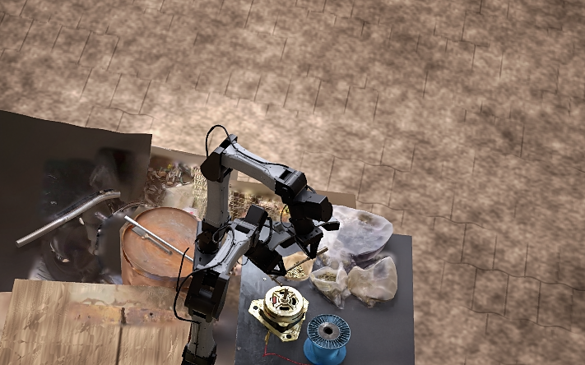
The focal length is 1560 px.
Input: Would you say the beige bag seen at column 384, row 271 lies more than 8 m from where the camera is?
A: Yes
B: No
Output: B
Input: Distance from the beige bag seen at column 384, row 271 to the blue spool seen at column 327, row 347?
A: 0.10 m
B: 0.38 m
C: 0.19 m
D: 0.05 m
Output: B
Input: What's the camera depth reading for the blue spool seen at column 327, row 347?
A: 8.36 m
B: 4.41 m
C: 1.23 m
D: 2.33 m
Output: B
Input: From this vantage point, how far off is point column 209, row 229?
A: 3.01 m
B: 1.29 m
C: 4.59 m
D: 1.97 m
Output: C
